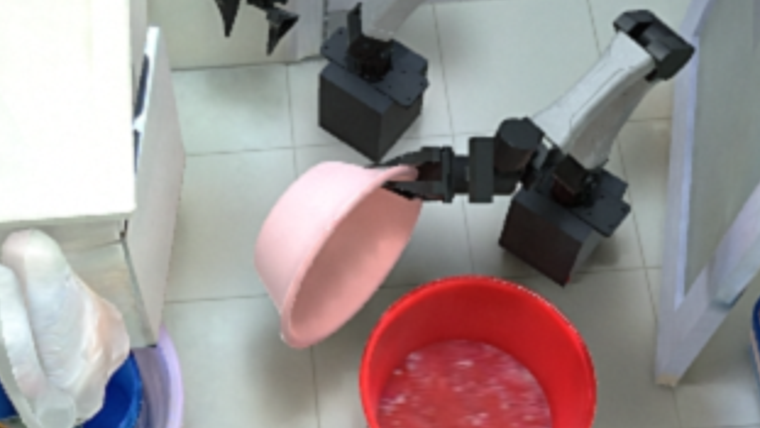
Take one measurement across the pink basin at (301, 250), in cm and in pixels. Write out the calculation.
Physical size ≈ 24.0 cm
Edge pixels: (278, 309), (382, 171)
Size in pixels = √((382 - 278)² + (309 - 171)²) = 173 px
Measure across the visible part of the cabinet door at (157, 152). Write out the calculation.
Physical size ≈ 38.6 cm
Edge pixels: (140, 320), (168, 54)
Size in pixels = √((168 - 140)² + (320 - 54)²) = 267 px
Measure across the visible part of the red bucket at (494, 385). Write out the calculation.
Physical size ≈ 35.3 cm
Edge pixels: (366, 423), (591, 355)
Size in pixels = √((591 - 366)² + (423 - 355)²) = 235 px
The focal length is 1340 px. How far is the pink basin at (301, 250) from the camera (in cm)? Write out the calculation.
Depth = focal length × physical size / size in pixels = 1340 × 24.0 / 173 = 185.9 cm
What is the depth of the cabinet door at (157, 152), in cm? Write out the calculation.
Depth = focal length × physical size / size in pixels = 1340 × 38.6 / 267 = 193.7 cm
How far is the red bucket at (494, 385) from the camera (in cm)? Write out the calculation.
Depth = focal length × physical size / size in pixels = 1340 × 35.3 / 235 = 201.3 cm
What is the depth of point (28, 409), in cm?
176.8
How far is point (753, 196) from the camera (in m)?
1.81
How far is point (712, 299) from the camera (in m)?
1.96
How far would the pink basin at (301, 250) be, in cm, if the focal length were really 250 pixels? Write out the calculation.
Depth = focal length × physical size / size in pixels = 250 × 24.0 / 173 = 34.7 cm
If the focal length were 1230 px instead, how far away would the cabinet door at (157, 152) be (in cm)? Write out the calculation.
Depth = focal length × physical size / size in pixels = 1230 × 38.6 / 267 = 177.8 cm
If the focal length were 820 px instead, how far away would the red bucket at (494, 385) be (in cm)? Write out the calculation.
Depth = focal length × physical size / size in pixels = 820 × 35.3 / 235 = 123.2 cm
